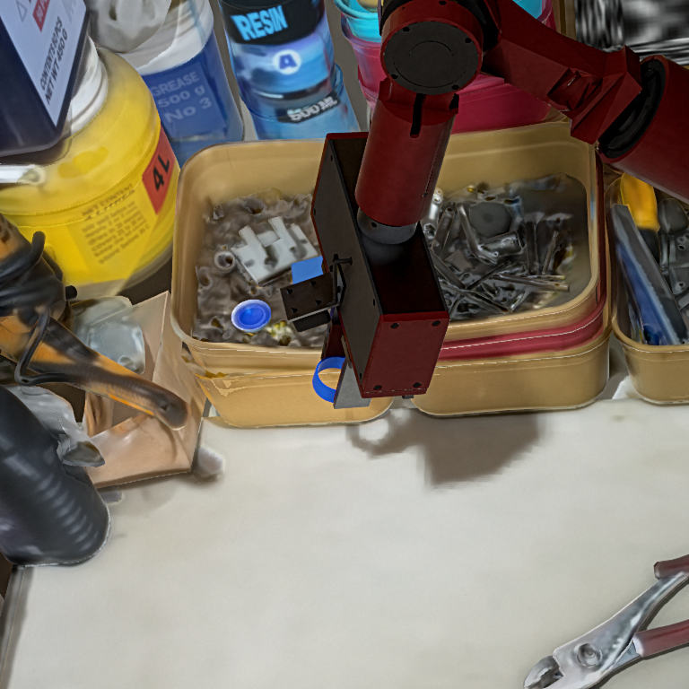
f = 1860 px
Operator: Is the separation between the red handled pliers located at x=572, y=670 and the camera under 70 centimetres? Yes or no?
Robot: no
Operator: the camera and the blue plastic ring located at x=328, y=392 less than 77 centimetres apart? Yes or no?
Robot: no
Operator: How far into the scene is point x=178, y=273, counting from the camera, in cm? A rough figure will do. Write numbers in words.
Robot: one hundred thirty-seven centimetres
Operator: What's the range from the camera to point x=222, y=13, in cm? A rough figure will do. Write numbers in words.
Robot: one hundred forty-four centimetres
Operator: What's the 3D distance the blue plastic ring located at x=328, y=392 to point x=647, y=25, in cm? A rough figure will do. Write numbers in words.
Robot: forty-four centimetres
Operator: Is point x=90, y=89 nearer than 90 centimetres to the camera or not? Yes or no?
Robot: no
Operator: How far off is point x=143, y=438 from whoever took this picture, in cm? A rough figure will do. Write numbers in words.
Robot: one hundred thirty-four centimetres
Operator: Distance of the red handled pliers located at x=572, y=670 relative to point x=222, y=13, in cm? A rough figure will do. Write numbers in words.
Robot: fifty-eight centimetres
